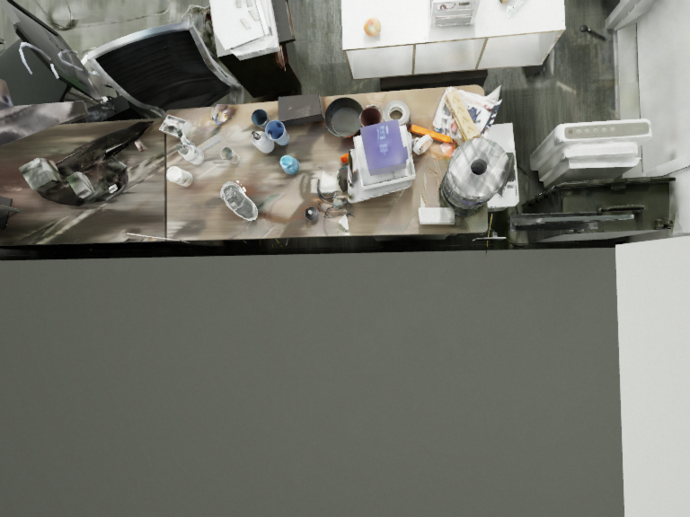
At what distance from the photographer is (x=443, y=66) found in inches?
85.79

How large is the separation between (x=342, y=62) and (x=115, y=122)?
1.391 metres

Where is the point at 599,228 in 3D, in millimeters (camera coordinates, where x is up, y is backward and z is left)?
(134, -1991, -1131)

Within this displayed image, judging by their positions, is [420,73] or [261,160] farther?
[420,73]

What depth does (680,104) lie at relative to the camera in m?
2.143

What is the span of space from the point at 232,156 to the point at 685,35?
2.171 metres

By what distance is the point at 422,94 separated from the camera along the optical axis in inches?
77.37

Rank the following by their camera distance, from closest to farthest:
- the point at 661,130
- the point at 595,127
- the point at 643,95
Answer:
1. the point at 595,127
2. the point at 661,130
3. the point at 643,95

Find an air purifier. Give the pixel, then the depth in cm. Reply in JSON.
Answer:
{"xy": [586, 139], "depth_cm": 212.8}

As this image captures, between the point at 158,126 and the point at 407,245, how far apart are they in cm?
149.9

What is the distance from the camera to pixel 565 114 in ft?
8.593

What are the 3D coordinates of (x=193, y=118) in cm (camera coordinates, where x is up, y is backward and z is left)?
(66.0, -210.4, 71.0)

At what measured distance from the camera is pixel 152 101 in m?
2.238

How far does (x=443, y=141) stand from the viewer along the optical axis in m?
1.927

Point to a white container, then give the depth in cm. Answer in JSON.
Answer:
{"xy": [358, 193], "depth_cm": 192.5}

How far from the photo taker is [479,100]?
192.9 cm

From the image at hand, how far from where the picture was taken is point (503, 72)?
2673mm

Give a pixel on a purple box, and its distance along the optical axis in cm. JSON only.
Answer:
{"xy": [382, 145], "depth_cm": 173.0}

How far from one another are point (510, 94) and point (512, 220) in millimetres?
1300

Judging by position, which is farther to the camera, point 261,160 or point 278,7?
point 278,7

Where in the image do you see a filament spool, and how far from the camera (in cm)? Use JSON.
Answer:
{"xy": [473, 185], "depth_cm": 152.7}
